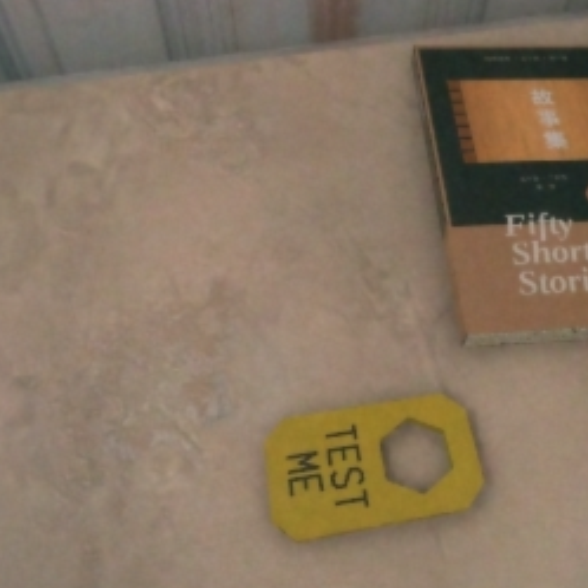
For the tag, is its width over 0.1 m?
no
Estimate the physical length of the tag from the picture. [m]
0.087
